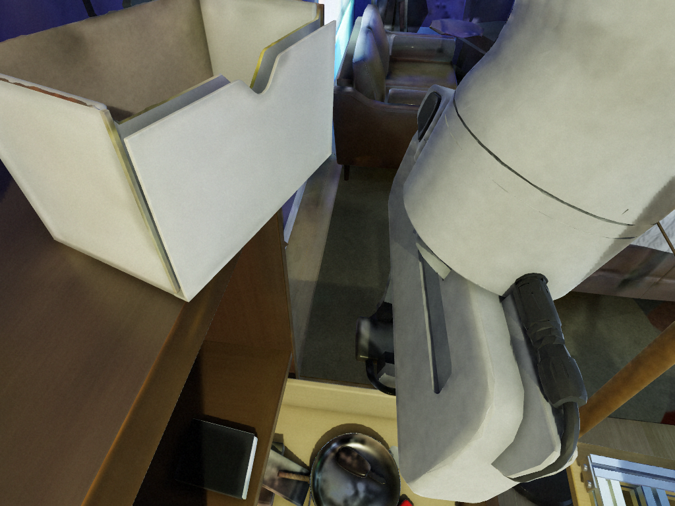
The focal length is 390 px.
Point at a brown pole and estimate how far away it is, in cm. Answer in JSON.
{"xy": [637, 370], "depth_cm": 99.0}
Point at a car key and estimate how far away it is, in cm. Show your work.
Location: (345, 458)
Endpoints: (338, 453), (384, 483)
Apparent span = sqrt((384 - 338)**2 + (483 - 453)**2) = 55 px
Physical span ~ 7.7 cm
Depth = focal length * physical span / apparent span = 390 * 7.7 / 55 = 54.6 cm
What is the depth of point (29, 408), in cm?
13.7
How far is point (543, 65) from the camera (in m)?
0.112
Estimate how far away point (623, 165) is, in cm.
11.1
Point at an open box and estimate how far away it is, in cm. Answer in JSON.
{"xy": [134, 179], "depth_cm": 12.9}
